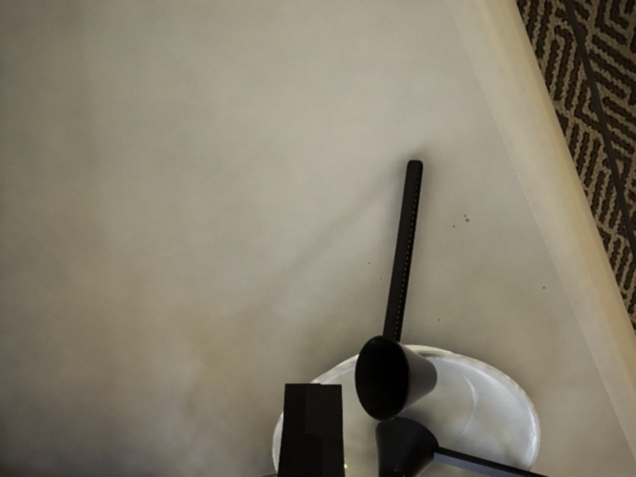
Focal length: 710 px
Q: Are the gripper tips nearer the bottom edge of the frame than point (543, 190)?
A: yes
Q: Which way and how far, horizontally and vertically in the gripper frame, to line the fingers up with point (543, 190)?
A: right by 10.2 centimeters, down by 4.1 centimeters
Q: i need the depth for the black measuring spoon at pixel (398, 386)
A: 32.4 centimeters
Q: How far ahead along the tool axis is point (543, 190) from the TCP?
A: 18.4 centimeters
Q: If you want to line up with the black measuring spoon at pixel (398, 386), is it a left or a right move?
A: right
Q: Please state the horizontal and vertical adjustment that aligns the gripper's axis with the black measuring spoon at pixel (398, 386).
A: right by 3.8 centimeters, down by 12.2 centimeters
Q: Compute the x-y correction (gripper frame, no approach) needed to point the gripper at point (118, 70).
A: left by 7.9 centimeters, up by 1.6 centimeters
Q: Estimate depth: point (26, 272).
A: 33.7 centimeters
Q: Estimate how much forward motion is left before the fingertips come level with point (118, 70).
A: 17.8 centimeters
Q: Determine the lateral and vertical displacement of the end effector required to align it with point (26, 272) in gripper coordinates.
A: left by 13.9 centimeters, down by 8.3 centimeters
